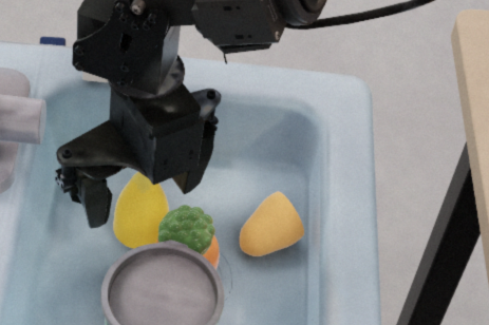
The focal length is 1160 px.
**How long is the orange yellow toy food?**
approx. 39 mm

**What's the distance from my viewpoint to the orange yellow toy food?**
approx. 686 mm

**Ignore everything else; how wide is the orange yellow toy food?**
approx. 28 mm

